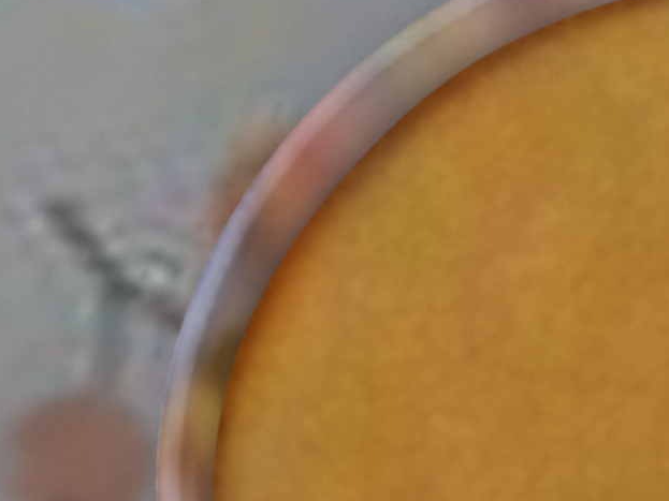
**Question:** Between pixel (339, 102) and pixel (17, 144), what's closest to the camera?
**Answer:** pixel (339, 102)

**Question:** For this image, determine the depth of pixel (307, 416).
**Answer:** 0.319 m

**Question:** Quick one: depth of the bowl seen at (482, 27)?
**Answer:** 0.329 m

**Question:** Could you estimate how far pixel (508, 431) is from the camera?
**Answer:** 0.312 m

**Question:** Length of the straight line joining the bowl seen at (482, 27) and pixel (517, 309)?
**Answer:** 0.033 m

